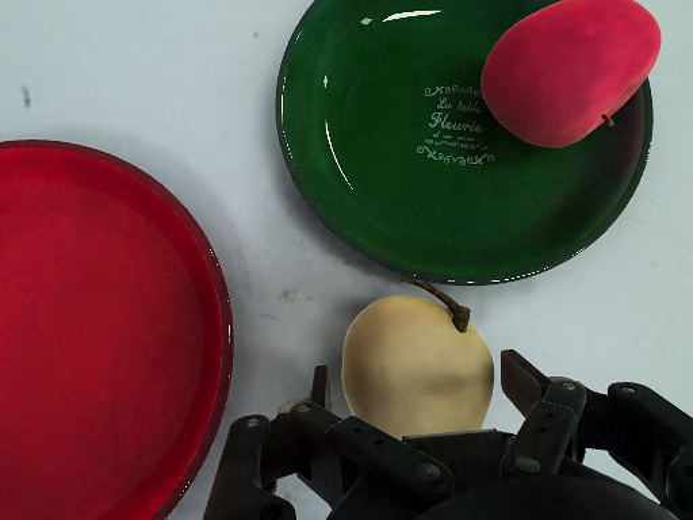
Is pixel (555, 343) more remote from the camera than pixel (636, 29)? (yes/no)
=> Yes.
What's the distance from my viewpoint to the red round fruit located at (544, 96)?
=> Roughly 7.6 inches.
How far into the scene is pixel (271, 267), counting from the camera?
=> Roughly 9.6 inches.
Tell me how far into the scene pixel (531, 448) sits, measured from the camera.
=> Roughly 4.1 inches.
